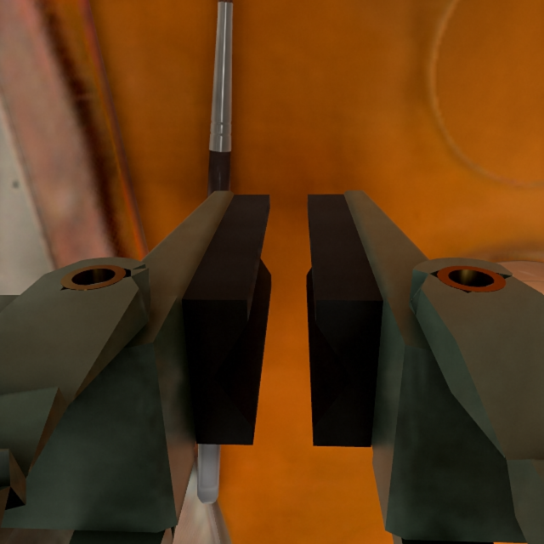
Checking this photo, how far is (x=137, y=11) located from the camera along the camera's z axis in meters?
0.12

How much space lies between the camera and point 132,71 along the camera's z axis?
13.2cm

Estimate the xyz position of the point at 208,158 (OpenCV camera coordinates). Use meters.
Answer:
(-0.019, -0.033, 0.140)

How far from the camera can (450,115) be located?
0.13m

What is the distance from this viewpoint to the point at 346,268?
0.06m

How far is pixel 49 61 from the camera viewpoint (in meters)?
0.11

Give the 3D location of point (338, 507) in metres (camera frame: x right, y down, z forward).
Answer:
(0.027, 0.095, 0.191)

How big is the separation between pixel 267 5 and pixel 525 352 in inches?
4.64

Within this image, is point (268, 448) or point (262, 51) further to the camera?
point (268, 448)

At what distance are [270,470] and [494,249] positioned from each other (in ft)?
0.38

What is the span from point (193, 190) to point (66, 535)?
107 millimetres

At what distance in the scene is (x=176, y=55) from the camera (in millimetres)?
129

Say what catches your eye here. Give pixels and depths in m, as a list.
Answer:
- fine brush (222, 171): 0.134 m

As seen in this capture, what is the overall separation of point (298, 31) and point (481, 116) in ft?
0.18

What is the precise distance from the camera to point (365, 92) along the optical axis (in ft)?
0.42

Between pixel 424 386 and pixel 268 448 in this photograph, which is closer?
pixel 424 386

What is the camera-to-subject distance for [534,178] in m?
0.14

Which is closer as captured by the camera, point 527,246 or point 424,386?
point 424,386
